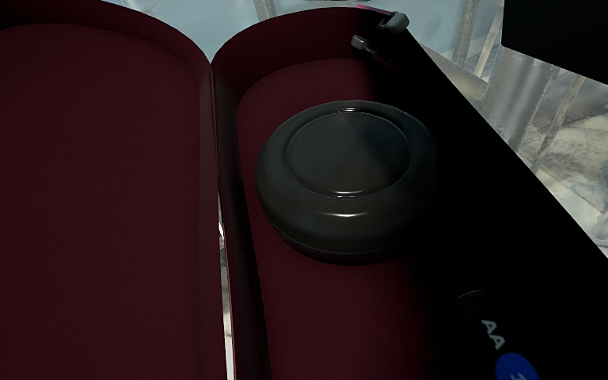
farther target (the point at column 28, row 182, the point at column 66, row 19) - The point at column 66, row 19
farther target (the point at column 180, row 133, the glossy black round container at pixel column 309, row 177) - The point at column 180, row 133
farther target (the point at column 66, row 370, the point at column 453, row 100) - The point at column 453, row 100
farther target (the point at column 191, row 53, the point at column 264, row 222) - The point at column 191, row 53
direct distance the glossy black round container at pixel column 309, row 177–the point at column 180, row 133 - 62 millimetres
direct distance the point at column 66, row 370–the point at column 28, row 182 - 59 millimetres
estimated 3D distance, the point at column 453, row 100 to the point at column 66, row 19 - 162 millimetres
